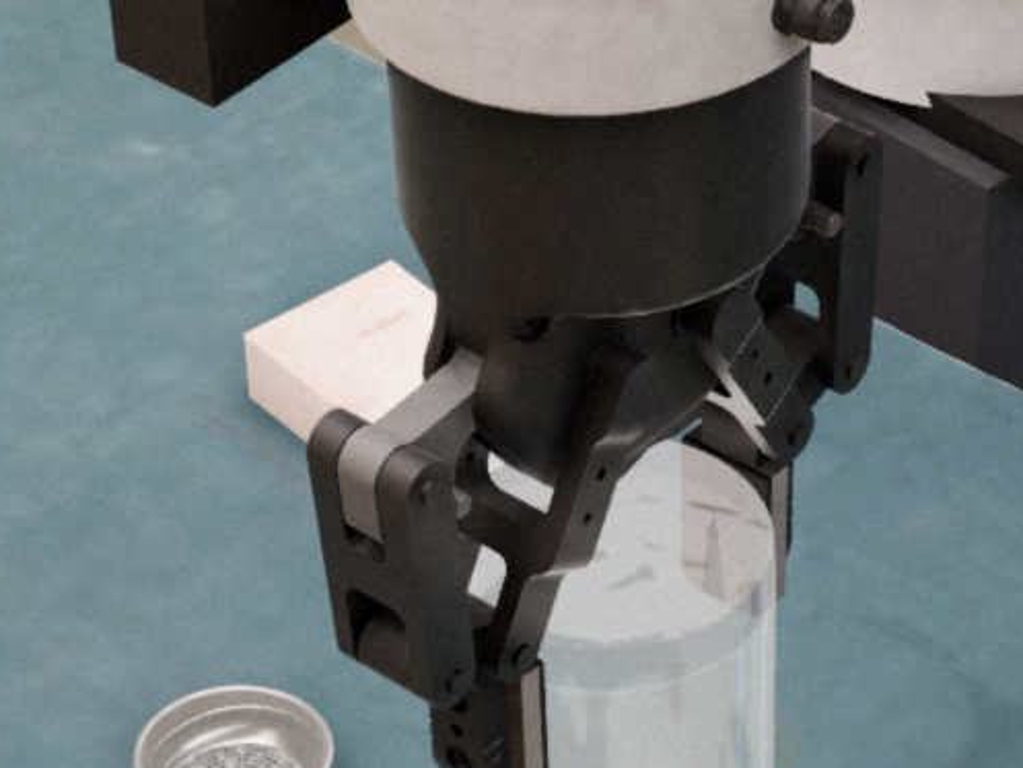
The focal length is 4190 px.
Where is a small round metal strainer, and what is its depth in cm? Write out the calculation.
Pixel: (241, 760)
Endpoints: (133, 766), (330, 766)
Span in pixels = 330 - 133 = 197 px
Physical span: about 5.0 cm
Depth = focal length * physical span / span in pixels = 4190 * 5.0 / 197 = 106.3 cm
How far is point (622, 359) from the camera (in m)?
0.760
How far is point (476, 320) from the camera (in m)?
0.744
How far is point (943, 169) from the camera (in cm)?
127.8
